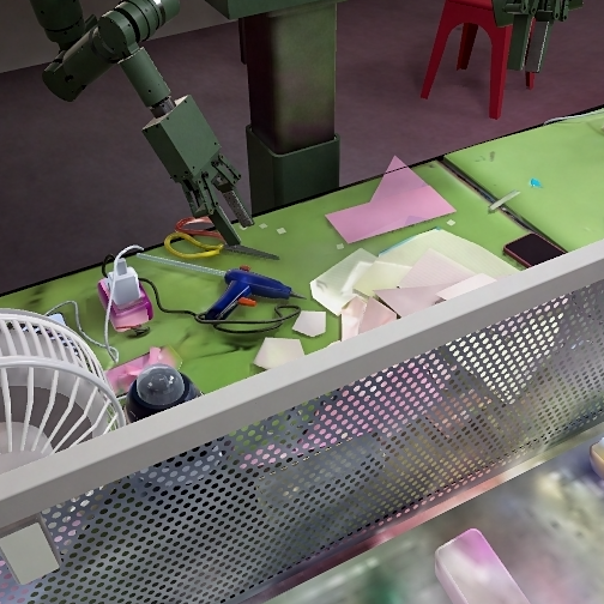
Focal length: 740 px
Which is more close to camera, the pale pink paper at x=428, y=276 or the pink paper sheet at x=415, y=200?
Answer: The pale pink paper
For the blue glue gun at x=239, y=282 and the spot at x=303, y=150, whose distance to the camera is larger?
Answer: The spot at x=303, y=150
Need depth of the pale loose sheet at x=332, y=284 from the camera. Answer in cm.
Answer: 114.6 cm
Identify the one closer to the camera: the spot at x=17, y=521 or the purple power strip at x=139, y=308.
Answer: The spot at x=17, y=521
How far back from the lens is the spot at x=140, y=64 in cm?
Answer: 103.7 cm
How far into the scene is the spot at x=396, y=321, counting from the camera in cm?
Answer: 61.9 cm
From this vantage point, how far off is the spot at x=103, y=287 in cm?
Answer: 110.5 cm
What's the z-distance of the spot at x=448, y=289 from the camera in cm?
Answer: 108.4 cm
